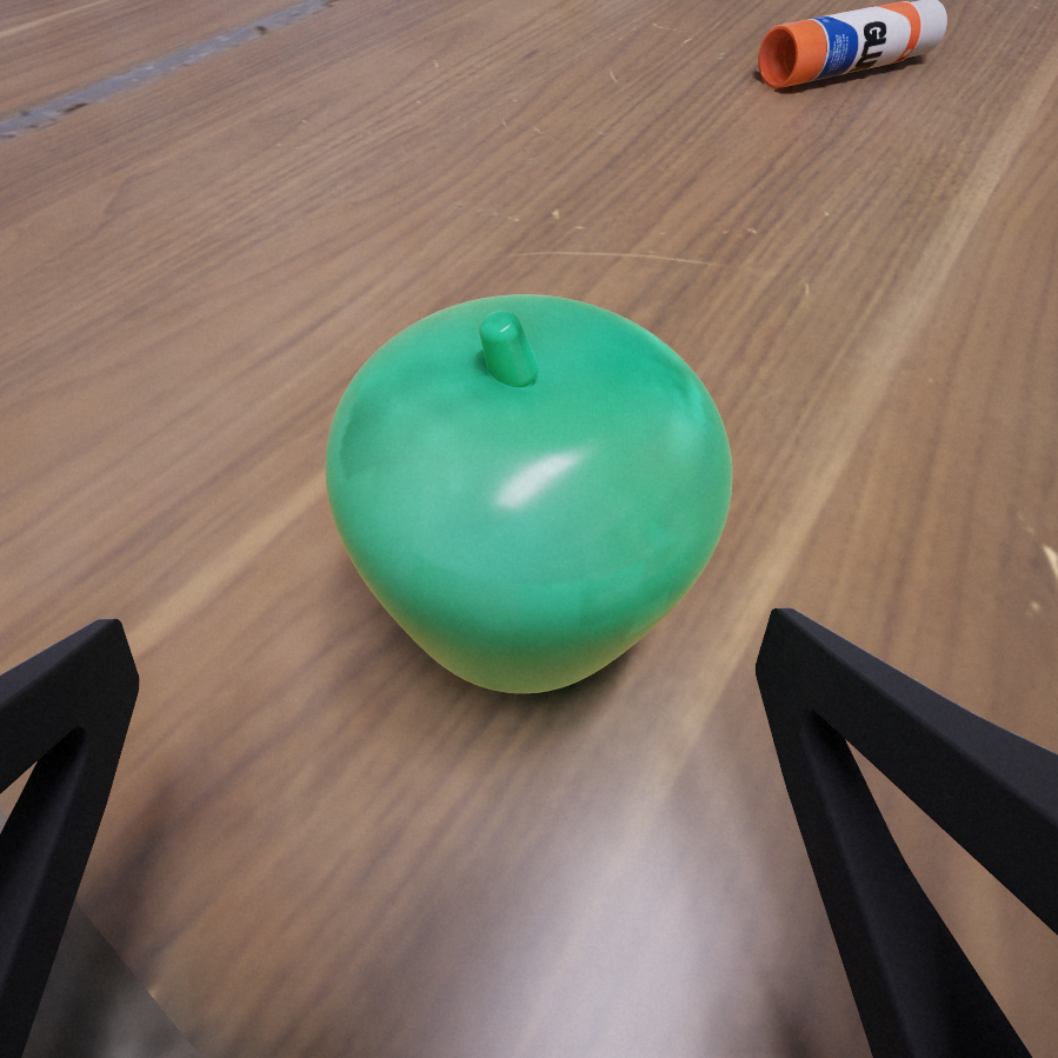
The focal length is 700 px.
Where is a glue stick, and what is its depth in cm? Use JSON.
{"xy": [882, 24], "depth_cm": 33.4}
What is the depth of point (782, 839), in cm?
13.3
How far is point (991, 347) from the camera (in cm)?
22.4
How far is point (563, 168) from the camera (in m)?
0.290
